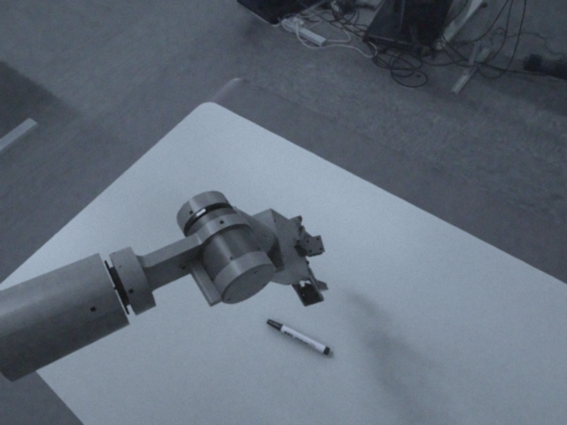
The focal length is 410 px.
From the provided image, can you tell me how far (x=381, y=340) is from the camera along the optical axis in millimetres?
784

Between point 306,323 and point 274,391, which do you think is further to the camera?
point 306,323

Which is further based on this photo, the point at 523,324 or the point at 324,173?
the point at 324,173

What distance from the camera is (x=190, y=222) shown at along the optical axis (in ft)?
1.319

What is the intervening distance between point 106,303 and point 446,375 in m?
0.643

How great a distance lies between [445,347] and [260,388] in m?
0.355

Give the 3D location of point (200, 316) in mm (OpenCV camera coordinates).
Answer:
(-171, 216, 841)

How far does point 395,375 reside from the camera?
74.8cm

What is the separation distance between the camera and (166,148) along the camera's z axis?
1.094 meters

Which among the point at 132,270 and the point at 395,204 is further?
the point at 395,204

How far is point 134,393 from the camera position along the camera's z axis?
77.3cm

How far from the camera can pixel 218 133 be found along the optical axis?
110.5 centimetres

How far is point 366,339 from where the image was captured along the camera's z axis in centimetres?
78.7

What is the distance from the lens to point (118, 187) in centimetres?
103.9

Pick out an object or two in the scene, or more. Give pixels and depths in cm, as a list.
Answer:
- white marker (297, 335): 78.8 cm

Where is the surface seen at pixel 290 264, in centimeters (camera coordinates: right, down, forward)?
(0.9, 7.1, 55.3)

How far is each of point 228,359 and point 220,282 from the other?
1.576 feet

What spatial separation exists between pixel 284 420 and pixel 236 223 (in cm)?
49.6
